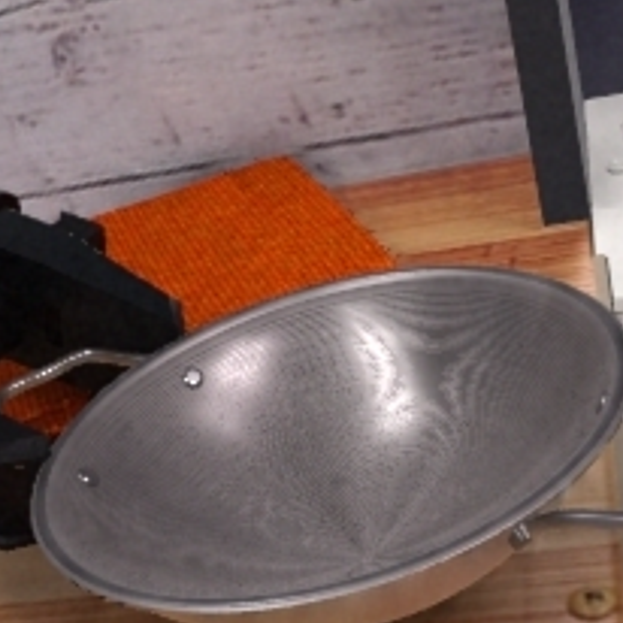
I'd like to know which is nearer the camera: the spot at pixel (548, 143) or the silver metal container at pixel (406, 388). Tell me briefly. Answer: The silver metal container at pixel (406, 388), by the look of it.
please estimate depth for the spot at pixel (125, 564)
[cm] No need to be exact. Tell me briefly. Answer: About 24 cm from the camera.
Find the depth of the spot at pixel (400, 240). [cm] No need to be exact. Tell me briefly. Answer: Its depth is about 37 cm.
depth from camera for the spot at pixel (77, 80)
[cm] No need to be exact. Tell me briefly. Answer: Somewhere near 41 cm.
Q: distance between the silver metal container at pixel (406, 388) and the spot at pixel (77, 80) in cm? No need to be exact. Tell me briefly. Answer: It's about 18 cm.
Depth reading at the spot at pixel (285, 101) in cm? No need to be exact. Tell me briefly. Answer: I'd say 41 cm.
